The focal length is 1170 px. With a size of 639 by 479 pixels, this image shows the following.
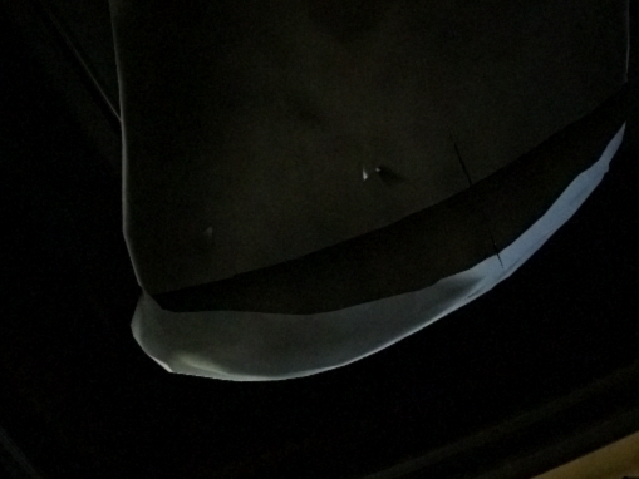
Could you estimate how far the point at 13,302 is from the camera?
0.654 feet

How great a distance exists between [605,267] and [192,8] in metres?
0.091

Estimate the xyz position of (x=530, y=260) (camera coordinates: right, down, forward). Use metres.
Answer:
(0.038, 0.004, 0.209)

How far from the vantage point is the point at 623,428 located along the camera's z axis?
0.183 meters

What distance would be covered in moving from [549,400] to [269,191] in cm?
6.7

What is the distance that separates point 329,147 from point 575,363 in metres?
0.069

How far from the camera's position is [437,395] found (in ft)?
0.645

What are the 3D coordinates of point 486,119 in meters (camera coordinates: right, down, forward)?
(0.020, -0.014, 0.141)

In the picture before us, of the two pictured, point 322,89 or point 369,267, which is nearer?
point 322,89

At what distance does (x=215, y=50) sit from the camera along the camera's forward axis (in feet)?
0.471

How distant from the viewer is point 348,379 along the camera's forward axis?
209mm

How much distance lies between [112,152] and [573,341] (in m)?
0.085

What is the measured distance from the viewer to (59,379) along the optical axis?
0.203 metres

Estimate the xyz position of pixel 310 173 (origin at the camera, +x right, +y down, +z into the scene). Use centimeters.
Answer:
(-0.1, -0.8, 14.3)

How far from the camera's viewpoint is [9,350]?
19.3cm

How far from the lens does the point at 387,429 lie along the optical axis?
197 mm

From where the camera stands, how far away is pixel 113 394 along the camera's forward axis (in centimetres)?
21.3

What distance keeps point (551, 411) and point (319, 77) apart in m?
0.077
